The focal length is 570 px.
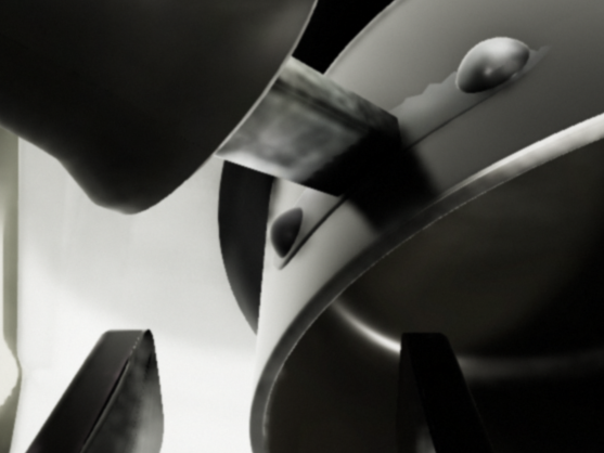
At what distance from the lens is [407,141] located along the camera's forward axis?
69mm

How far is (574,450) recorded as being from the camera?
16.3 centimetres

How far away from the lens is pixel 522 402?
176 millimetres

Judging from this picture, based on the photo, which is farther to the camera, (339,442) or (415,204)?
(339,442)

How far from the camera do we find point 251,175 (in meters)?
0.149

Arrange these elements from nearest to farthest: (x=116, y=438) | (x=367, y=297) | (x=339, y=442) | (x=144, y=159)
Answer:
(x=144, y=159), (x=116, y=438), (x=339, y=442), (x=367, y=297)

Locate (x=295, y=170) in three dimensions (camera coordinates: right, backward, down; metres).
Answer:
(-0.001, -0.067, -0.007)

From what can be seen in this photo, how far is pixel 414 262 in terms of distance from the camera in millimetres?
154

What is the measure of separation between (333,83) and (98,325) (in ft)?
0.512

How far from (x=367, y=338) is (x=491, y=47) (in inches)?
4.73

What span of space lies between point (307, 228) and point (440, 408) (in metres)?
0.030

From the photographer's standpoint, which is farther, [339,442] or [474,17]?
[339,442]

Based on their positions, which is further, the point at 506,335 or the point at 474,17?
the point at 506,335

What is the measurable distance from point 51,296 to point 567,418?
16.1 centimetres

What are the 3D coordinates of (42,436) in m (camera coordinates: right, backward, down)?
(-0.029, -0.063, 0.023)

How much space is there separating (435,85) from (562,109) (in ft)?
0.066

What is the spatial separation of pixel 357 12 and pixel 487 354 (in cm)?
11.7

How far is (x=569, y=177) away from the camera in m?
0.133

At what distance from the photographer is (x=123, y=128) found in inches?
1.74

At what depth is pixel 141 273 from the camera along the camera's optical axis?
0.180 m

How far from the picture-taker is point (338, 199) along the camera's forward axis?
75 mm

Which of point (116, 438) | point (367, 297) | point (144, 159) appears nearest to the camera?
point (144, 159)

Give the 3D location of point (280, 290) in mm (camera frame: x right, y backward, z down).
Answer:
(-3, -83, 9)
